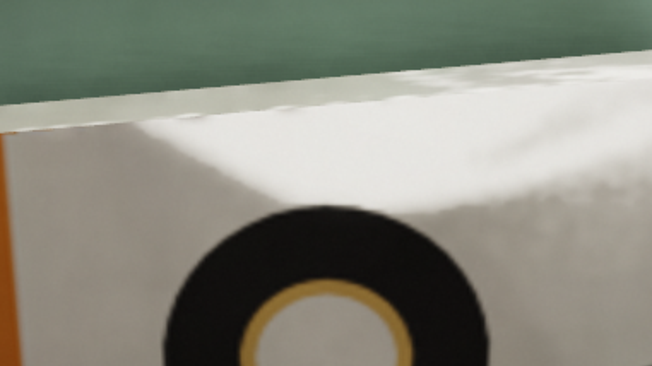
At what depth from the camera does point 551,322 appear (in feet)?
0.503

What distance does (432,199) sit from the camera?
14.9 cm

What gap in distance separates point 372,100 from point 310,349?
0.034 metres

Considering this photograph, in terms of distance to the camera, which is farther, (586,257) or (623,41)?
(623,41)

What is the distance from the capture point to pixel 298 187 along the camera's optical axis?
14.8 centimetres

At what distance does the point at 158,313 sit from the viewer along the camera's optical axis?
0.153 metres

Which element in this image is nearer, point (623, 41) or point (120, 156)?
point (120, 156)

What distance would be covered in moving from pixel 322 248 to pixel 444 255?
1.5cm

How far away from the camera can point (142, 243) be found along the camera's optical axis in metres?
0.150

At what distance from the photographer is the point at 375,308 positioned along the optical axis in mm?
153

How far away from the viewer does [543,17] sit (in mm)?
183

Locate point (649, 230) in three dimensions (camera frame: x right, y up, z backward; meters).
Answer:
(0.041, -0.006, -0.150)

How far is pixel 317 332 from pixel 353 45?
0.051 meters

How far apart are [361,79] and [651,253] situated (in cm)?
4.4

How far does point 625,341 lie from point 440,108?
40mm

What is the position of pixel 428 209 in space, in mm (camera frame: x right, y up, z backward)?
(13, -3, -149)

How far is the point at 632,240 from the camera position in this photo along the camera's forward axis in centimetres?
15.1

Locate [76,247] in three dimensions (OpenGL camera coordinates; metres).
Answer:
(-0.032, -0.008, -0.150)

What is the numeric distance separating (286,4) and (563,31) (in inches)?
1.67

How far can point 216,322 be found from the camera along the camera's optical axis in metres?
0.153
